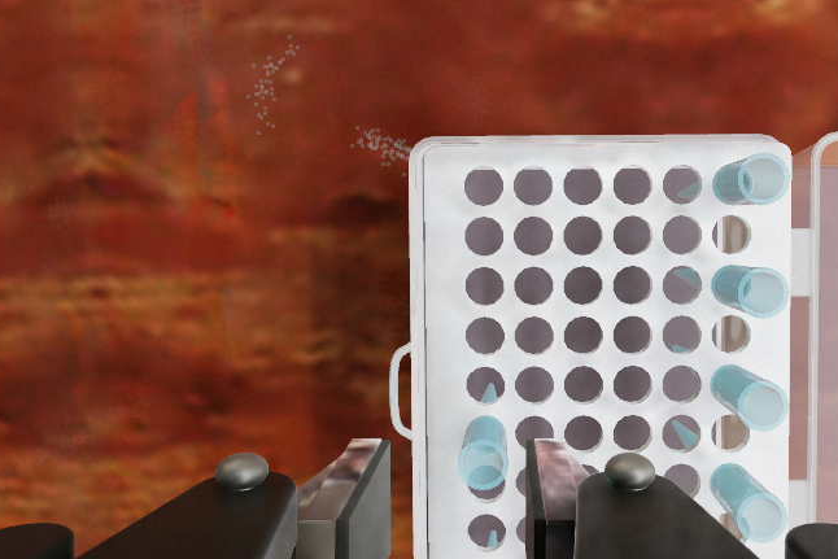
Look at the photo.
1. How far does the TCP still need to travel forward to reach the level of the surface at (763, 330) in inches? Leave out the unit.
1.3
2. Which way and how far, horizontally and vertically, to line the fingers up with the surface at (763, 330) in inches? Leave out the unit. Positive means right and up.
[2.5, 0.9]
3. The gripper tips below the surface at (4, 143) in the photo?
yes
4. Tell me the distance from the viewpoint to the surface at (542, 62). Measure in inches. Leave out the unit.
8.4
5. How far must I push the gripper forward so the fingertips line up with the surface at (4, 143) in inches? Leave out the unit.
3.5
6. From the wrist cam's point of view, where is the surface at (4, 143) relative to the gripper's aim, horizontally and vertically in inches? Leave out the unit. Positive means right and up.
[-5.3, 2.7]
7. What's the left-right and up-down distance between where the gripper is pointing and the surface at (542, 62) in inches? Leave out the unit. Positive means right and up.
[0.7, 3.6]
